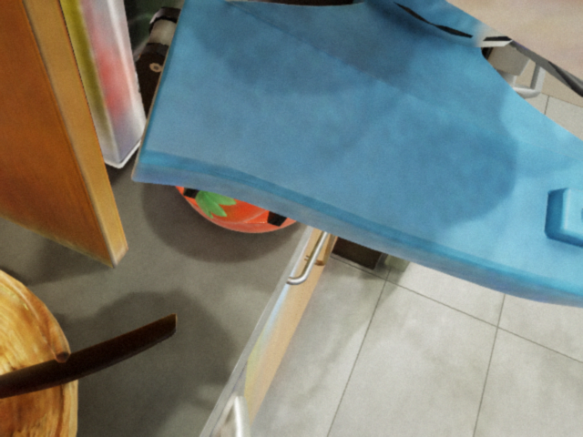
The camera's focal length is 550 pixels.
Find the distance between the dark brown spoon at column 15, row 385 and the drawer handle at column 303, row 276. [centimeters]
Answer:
29.7
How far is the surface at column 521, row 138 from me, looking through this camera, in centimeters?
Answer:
13.5
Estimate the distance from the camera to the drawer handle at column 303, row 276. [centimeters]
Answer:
55.0
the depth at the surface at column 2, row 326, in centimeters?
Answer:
36.4
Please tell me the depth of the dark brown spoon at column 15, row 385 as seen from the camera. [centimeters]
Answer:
30.5
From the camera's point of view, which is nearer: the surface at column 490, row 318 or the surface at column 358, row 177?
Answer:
surface at column 358, row 177
